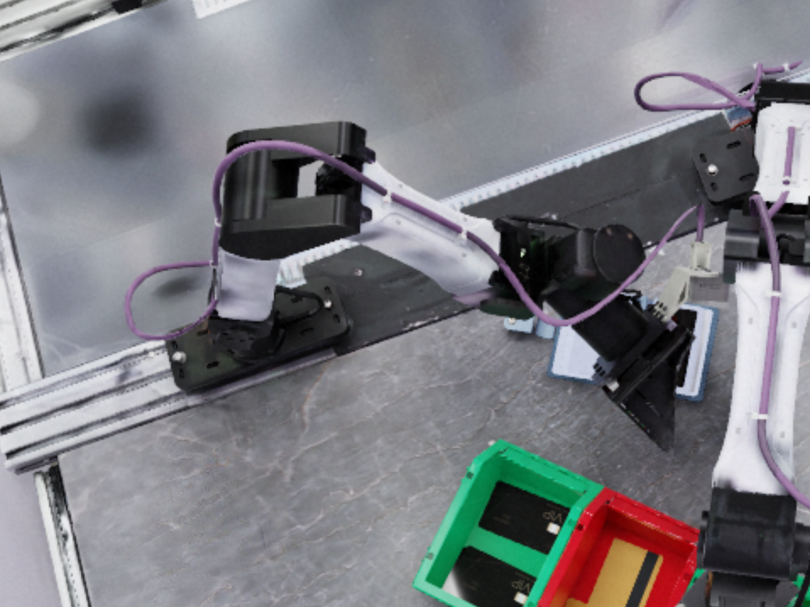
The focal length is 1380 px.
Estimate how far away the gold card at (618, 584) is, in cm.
138.0
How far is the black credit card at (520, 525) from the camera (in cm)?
146.0
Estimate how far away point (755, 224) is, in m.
1.104
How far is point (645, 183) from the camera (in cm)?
150.3
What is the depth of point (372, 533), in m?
1.451
